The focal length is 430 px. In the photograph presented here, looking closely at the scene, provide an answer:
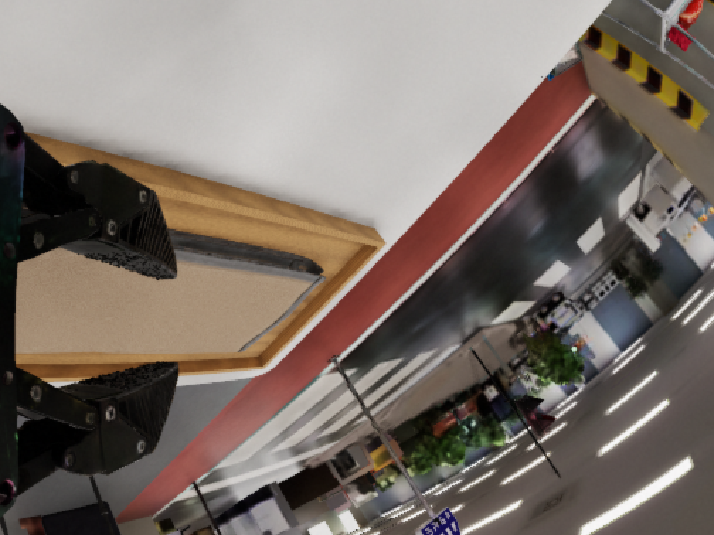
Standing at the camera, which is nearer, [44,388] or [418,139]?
[44,388]

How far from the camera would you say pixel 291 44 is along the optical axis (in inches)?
10.11

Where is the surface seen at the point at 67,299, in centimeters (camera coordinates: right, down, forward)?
(-21.8, 2.5, 26.9)

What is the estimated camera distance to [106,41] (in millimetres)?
185

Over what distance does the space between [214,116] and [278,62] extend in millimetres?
58

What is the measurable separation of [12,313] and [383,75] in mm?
323

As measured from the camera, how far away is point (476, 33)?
1.104 ft

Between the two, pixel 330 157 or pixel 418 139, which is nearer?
pixel 330 157

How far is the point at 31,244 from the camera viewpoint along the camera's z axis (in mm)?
82

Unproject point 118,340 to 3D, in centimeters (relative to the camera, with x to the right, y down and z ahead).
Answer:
(-22.8, 7.2, 35.9)

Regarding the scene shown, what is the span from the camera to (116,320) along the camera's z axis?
0.33 metres

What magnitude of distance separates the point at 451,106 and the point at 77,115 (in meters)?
0.34

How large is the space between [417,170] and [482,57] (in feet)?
0.47

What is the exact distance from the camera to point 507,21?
13.52 inches

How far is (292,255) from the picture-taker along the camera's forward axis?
43.3cm

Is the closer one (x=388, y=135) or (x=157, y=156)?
(x=157, y=156)

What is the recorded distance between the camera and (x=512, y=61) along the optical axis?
39.4 centimetres
